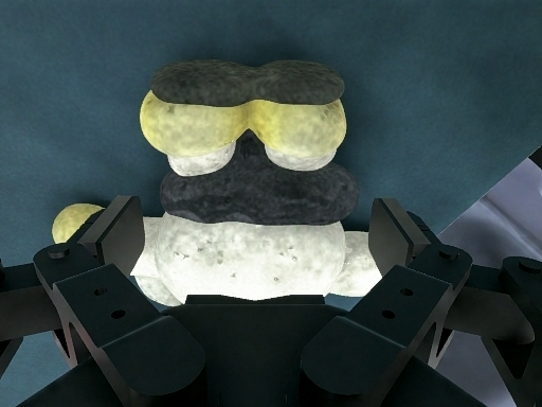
- Using depth, how far is the surface at <394, 395> from the surface at <462, 68>?
(A) 13.9cm
(B) 6.6cm
- (A) 13.9cm
- Compared with the surface at <224, 192>, is the surface at <451, 320> closer to the camera?
(A) Yes
(B) No
- (A) Yes
- what is distance of the surface at <73, 265> to the camera
(A) 9.6cm
(B) 5.4cm
(C) 17.0cm
(D) 3.0cm
- (A) 9.6cm
- is the surface at <462, 68> closer than 12cm to the camera
(A) Yes
(B) No
- (B) No
- closest to cam between the surface at <456, 286> and the surface at <279, 282>?
(A) the surface at <279, 282>
(B) the surface at <456, 286>
- (B) the surface at <456, 286>
- what is distance of the surface at <394, 395> to the camera
(A) 2.2cm
(B) 6.4cm
(C) 1.3cm
(D) 3.7cm
- (B) 6.4cm
